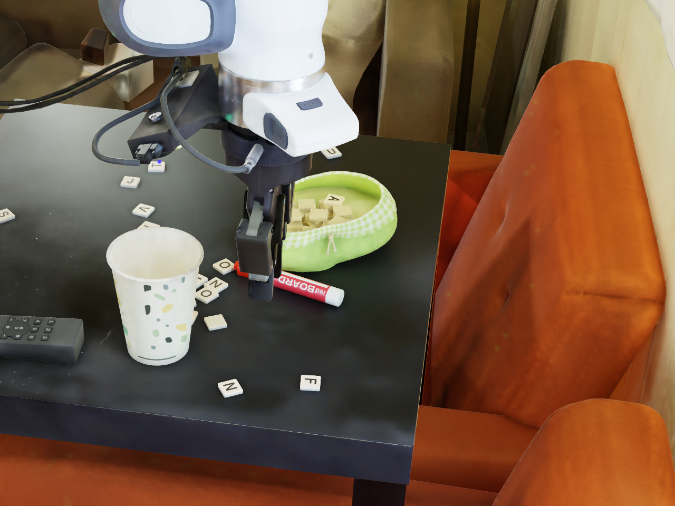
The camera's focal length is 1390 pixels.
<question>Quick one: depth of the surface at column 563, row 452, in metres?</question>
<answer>Approx. 1.33m.</answer>
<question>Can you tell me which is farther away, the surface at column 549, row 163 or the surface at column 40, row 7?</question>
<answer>The surface at column 40, row 7.</answer>
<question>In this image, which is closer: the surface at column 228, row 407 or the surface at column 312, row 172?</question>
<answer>The surface at column 228, row 407.</answer>
